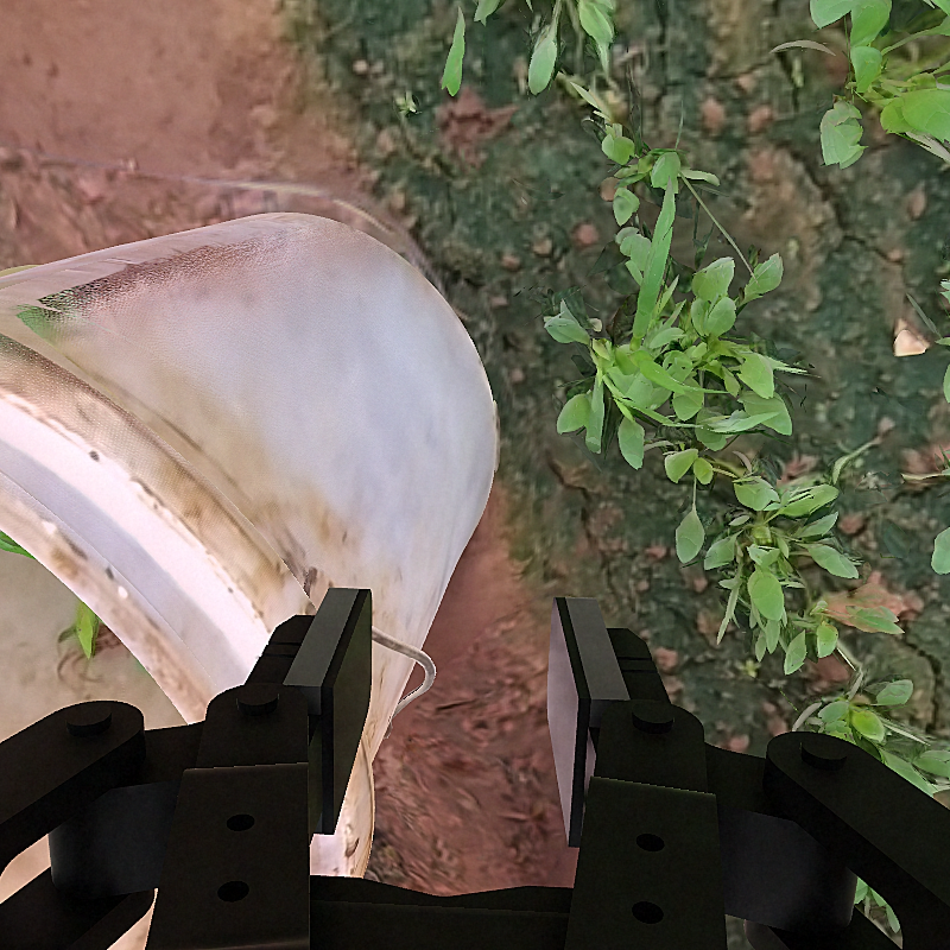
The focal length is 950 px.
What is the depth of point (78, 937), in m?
0.104
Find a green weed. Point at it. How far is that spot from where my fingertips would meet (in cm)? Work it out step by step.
Where the fingertips would meet: pixel (459, 663), depth ≈ 15.4 cm
Green weed: pixel (616, 266), depth ≈ 50.4 cm
Ahead = object depth - fingertip depth = 50.4 - 15.4 = 35.0 cm
Right of the fingertips ≈ 8.7 cm
Down from the fingertips ≈ -14.2 cm
Distance = √(ahead² + right² + down²) = √(35.0² + 8.7² + (-14.2)²) = 38.8 cm
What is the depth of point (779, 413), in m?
0.473
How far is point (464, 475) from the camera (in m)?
0.420
